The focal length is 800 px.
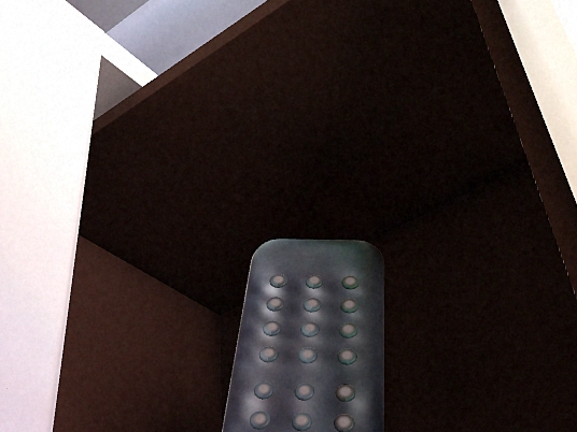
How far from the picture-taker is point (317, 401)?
23.2 centimetres

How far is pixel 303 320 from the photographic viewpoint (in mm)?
254

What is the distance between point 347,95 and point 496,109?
0.07m

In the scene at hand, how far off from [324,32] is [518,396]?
175 mm

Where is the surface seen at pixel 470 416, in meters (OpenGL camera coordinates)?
(0.080, -0.088, -0.351)

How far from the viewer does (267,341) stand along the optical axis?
249 millimetres

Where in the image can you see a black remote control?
(332,293)

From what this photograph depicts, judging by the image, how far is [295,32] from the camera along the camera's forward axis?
0.32m

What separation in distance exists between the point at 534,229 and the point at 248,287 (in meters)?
0.17

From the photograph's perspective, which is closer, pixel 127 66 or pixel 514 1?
pixel 514 1

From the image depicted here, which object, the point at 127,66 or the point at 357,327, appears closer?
the point at 357,327

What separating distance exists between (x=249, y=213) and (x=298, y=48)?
0.361 ft

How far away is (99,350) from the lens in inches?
15.48

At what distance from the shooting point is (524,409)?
337 millimetres

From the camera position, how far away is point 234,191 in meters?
0.40

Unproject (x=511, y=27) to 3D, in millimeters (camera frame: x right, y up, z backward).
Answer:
(59, 50, -210)

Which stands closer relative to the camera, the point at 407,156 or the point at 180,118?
the point at 180,118

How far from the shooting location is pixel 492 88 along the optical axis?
35.6 centimetres
